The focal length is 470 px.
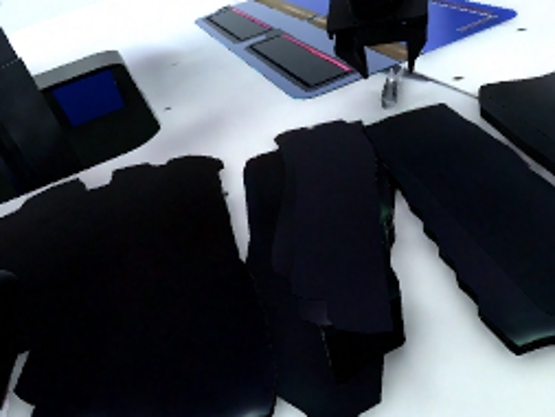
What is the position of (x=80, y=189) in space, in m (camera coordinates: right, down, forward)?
(-0.232, -0.021, 0.554)

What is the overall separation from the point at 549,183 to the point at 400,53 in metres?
0.350

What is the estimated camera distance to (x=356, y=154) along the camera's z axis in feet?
1.465

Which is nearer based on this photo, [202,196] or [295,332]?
[295,332]

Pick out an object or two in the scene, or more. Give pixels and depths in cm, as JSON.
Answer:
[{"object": "blue tray", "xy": [297, 53], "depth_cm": 75.9}]

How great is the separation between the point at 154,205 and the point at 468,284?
30.1 cm

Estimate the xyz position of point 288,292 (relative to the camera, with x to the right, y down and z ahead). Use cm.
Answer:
(0.8, 6.4, 35.2)

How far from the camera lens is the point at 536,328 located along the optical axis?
10.81 inches

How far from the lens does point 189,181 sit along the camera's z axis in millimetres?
507

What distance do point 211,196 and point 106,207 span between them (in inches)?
4.61

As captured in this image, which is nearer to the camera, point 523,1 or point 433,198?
point 433,198

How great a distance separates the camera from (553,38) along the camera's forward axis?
59.4 centimetres

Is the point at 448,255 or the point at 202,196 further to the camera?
the point at 202,196

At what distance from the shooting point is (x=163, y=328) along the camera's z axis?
33.9cm

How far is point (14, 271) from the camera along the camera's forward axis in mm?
442

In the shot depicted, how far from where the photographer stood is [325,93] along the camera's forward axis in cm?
62.1

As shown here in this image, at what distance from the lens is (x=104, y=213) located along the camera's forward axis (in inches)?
18.94

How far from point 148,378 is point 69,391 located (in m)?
0.057
